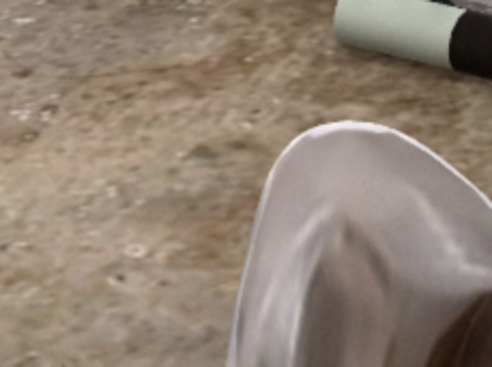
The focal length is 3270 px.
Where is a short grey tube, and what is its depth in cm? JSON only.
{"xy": [411, 35], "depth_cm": 95.2}
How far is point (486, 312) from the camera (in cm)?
63.8
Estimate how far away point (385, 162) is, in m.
0.685
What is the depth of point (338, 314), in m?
0.673
